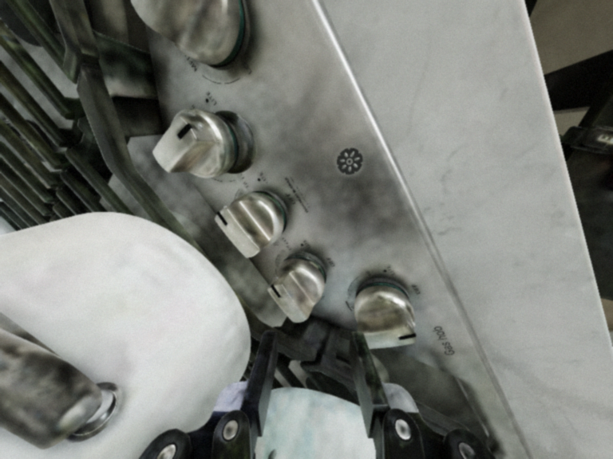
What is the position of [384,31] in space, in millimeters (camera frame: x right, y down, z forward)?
(41, -104, 99)

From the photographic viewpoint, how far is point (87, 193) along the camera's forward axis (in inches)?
7.12

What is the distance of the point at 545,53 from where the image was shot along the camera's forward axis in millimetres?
651

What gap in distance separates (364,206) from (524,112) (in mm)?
90

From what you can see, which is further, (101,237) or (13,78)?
(13,78)

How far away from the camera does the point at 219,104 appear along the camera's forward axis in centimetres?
13.1

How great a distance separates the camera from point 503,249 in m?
0.125

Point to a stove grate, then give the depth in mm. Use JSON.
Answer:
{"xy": [125, 72], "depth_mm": 130}

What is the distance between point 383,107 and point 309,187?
0.217ft

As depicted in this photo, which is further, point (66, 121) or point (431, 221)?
point (66, 121)

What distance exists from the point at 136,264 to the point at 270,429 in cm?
17.4

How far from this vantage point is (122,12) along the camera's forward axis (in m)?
0.157

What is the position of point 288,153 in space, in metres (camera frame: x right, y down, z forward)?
(-0.013, -0.053, 0.132)

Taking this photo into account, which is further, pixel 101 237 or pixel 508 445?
pixel 508 445

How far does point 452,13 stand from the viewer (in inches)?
3.52

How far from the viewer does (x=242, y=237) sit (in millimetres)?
122

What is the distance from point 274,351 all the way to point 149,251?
95mm

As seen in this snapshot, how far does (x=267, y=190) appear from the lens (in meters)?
0.148

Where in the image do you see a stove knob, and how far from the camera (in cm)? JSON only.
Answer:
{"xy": [293, 276], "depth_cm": 14.2}
